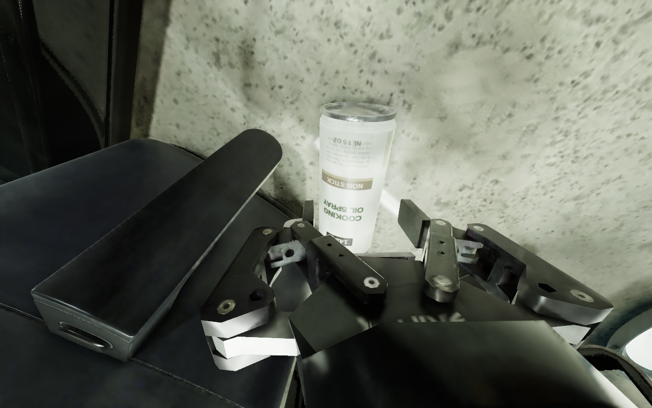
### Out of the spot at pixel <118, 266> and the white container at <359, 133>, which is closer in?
the spot at pixel <118, 266>

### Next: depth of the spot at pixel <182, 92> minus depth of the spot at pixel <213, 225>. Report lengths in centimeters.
8.1 cm

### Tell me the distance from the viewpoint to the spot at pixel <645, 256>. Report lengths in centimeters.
18.8 cm

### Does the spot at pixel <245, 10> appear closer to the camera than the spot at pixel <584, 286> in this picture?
no

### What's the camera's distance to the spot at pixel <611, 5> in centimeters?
11.2 cm

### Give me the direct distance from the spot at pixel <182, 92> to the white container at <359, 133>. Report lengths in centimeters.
17.0 cm

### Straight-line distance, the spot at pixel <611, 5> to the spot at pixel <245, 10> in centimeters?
21.5 cm

